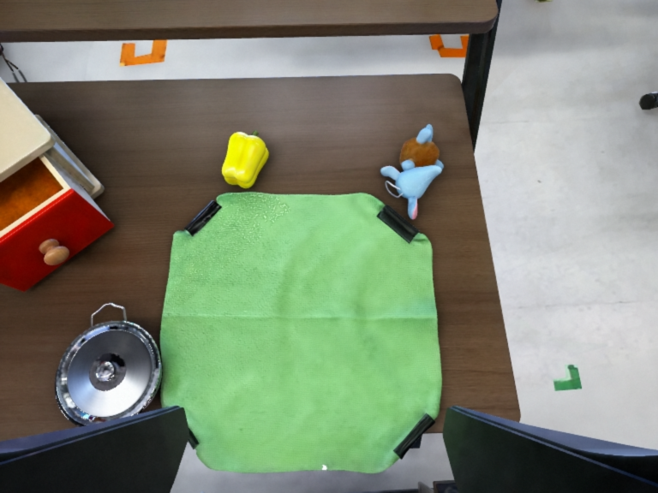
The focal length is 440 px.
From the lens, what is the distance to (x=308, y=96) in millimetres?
580

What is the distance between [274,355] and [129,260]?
0.653ft

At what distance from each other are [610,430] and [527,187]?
69.4 centimetres

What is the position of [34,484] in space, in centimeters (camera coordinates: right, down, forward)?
(-4.3, 3.4, 6.3)

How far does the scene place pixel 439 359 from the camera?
453 millimetres

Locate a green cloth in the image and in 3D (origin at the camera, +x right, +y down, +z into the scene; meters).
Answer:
(282, 379), at (-0.048, 0.136, 0.445)

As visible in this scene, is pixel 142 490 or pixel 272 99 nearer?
pixel 142 490

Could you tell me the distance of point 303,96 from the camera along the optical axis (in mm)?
580

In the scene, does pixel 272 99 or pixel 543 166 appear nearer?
pixel 272 99

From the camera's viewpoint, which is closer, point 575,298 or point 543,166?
point 575,298

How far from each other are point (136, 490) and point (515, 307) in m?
1.24

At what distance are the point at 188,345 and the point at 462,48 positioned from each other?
1.48 metres

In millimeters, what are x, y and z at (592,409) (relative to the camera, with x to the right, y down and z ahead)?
(664, 411, 1101)

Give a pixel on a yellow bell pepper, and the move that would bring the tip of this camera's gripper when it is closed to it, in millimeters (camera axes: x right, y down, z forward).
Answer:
[245, 157], offset (-92, -151, 374)

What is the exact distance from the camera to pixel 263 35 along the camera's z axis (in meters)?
0.46

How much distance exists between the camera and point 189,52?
151.5 centimetres

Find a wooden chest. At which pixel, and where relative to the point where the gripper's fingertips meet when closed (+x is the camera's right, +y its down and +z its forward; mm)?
[80,218], offset (-252, -78, 325)

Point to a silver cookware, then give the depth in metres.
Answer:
[119, 377], 0.414 metres

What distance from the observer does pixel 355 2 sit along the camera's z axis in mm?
466

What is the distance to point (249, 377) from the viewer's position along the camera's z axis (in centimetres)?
44.5

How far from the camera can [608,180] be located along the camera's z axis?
135.0 centimetres
